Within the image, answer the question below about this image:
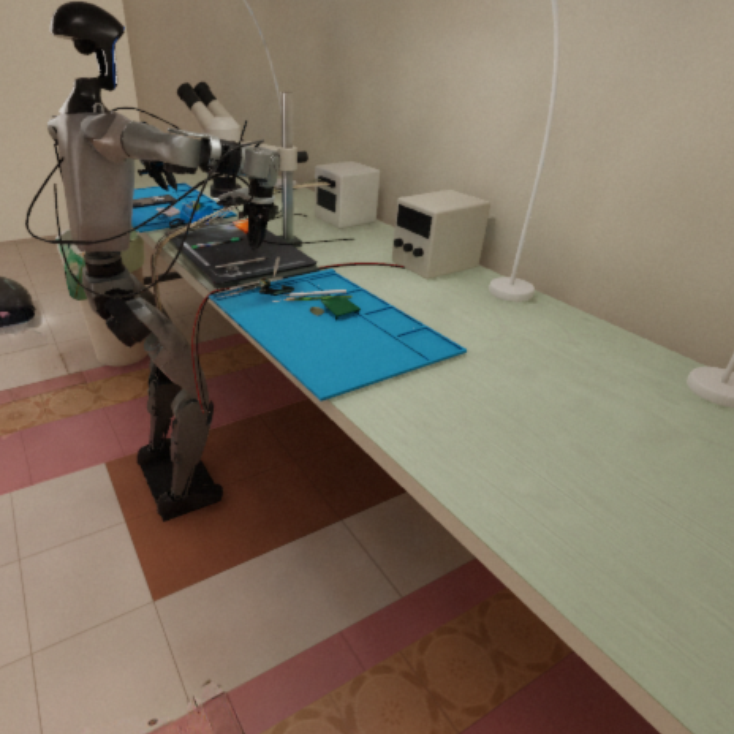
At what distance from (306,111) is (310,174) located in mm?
200

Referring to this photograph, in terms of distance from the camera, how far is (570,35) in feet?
3.273

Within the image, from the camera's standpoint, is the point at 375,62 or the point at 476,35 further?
the point at 375,62

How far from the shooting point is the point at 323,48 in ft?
5.172

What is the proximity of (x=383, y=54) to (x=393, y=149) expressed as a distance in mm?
233

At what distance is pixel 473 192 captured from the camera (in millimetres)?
1268

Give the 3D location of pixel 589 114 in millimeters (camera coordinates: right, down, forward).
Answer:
(386, -458, 1010)

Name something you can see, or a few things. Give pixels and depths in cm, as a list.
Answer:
- black mat [200,257]: 117.5 cm
- light grey box [350,203]: 144.0 cm
- blue silicone mat [383,331]: 96.9 cm
- black bag [8,295]: 238.6 cm
- microscope [287,160]: 120.4 cm

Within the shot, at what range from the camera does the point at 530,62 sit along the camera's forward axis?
42.14 inches

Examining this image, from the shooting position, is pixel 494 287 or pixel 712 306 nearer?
pixel 712 306

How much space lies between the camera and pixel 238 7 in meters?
1.925

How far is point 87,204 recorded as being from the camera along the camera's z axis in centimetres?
103.8

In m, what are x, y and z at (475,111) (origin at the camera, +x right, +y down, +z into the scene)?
(0.223, -0.568, 1.203)

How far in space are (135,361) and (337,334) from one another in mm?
1570

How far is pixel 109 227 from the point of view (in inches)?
42.83

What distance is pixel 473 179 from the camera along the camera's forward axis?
125.8cm

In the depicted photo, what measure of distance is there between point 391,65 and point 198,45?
4.714ft

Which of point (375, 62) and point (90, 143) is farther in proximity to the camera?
point (375, 62)
